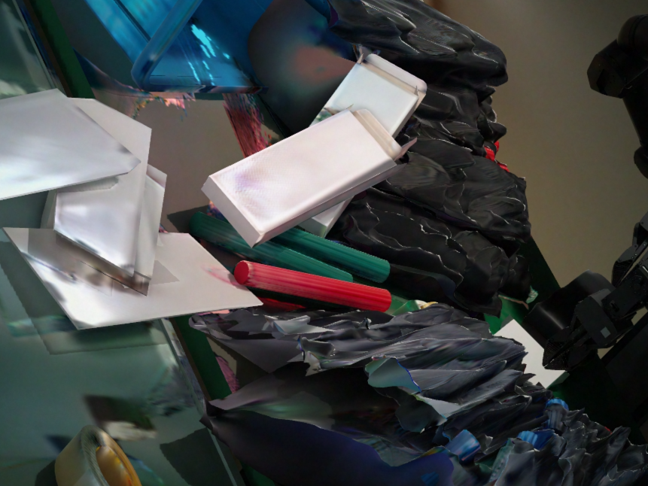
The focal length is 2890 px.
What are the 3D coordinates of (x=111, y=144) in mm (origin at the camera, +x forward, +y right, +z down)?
(4382, -322, -150)

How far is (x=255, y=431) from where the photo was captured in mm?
4092

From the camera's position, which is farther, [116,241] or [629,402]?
[629,402]

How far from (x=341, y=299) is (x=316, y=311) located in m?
0.050

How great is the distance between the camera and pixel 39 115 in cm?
436.3

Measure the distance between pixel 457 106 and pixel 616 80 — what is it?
0.342m

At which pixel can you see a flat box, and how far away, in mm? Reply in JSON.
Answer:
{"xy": [29, 155], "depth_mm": 4262}

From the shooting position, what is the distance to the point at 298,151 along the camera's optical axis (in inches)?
180.58

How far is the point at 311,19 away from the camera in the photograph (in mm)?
4897

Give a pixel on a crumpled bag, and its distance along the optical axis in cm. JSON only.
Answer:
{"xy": [449, 351], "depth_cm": 428.7}

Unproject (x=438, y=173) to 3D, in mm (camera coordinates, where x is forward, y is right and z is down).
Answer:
(4770, 189, -115)

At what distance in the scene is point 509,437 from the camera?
4.287m

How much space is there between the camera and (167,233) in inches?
174.29

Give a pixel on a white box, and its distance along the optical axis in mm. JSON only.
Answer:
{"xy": [239, 190], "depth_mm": 4483}

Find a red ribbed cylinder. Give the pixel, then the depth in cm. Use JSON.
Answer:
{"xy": [324, 292], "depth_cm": 450.7}

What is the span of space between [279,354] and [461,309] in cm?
62.4

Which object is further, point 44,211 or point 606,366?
point 606,366

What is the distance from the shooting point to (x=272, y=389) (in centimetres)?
417.8

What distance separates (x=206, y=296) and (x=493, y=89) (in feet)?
2.966

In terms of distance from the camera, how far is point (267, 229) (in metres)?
4.459
